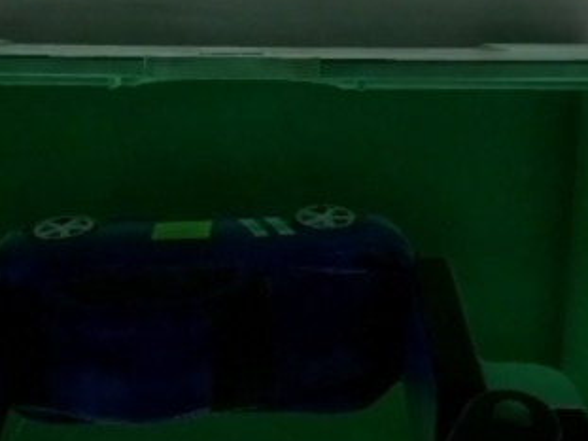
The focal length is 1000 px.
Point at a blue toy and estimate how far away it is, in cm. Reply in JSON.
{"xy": [114, 351], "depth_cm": 14.5}
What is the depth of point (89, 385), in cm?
14.8
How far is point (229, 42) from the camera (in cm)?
18.9
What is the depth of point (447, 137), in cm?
18.9
